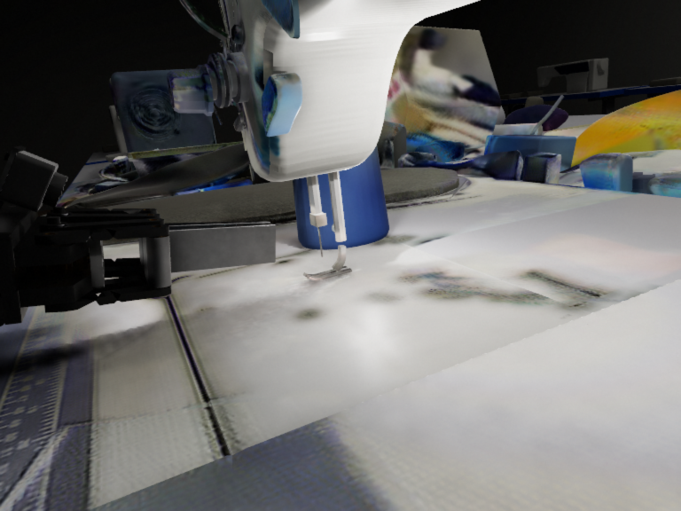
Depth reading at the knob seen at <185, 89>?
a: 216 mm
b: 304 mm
a

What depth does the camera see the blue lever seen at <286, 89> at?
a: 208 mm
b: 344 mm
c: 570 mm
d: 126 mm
a

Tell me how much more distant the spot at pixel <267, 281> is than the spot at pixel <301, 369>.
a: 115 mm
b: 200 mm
a

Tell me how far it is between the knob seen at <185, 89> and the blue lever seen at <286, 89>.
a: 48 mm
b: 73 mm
a

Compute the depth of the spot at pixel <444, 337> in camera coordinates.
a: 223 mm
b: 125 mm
a

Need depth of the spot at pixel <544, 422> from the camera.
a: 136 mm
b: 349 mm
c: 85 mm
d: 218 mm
a

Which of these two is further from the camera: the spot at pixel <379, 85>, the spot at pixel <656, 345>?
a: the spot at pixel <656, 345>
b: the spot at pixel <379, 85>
b

